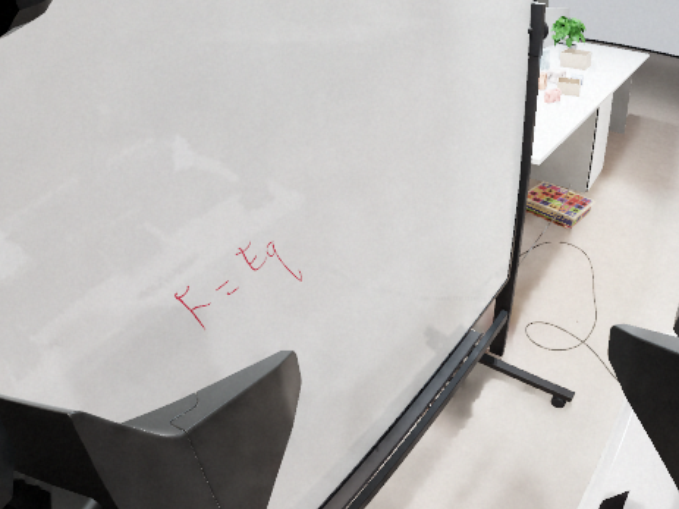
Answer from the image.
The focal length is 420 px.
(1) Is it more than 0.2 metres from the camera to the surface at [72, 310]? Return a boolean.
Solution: True
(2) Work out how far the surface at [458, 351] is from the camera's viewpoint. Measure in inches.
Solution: The estimated depth of the surface at [458, 351] from the camera is 34.8 inches.
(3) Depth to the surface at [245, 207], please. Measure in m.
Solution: The distance from the camera to the surface at [245, 207] is 0.347 metres.
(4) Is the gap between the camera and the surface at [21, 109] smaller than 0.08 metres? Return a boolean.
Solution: False
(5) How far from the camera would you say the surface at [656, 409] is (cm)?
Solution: The camera is separated from the surface at [656, 409] by 7.2 centimetres.
